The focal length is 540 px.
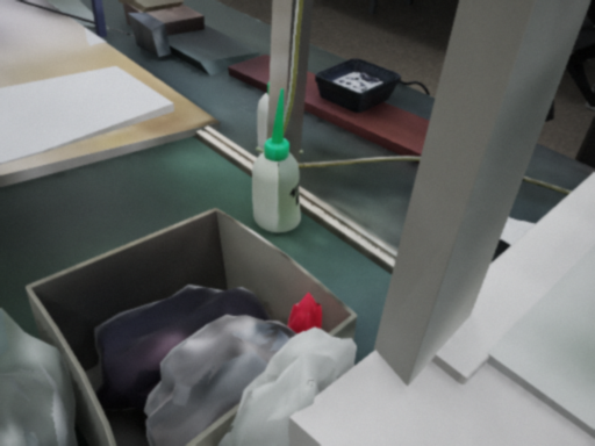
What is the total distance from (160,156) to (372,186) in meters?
0.313

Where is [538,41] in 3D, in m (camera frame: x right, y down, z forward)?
(0.093, -0.070, 0.210)

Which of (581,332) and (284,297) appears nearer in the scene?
(581,332)

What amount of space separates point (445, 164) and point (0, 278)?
52.2 centimetres

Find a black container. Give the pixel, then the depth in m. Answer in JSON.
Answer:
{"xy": [368, 87], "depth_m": 0.925}

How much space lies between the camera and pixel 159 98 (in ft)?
2.910

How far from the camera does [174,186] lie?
2.431 ft

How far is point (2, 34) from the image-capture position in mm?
1082

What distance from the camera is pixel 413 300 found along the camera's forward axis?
0.974ft

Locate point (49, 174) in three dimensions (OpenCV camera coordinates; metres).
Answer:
(-0.340, -0.066, 0.742)

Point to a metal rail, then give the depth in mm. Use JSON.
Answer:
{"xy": [344, 224], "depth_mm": 692}

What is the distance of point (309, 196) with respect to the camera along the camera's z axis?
72.7cm

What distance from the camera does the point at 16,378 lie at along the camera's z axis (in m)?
0.341

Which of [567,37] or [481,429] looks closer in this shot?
[567,37]

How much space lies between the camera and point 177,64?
3.491ft

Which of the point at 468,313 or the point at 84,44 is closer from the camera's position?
the point at 468,313

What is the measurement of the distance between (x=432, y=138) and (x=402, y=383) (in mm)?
161

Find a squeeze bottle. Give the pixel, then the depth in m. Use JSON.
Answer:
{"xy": [281, 211], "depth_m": 0.655}

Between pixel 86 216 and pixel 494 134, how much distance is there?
22.47 inches

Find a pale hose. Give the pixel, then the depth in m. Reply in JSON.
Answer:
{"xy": [381, 159], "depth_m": 0.787}

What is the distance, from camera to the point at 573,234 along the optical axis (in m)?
0.451
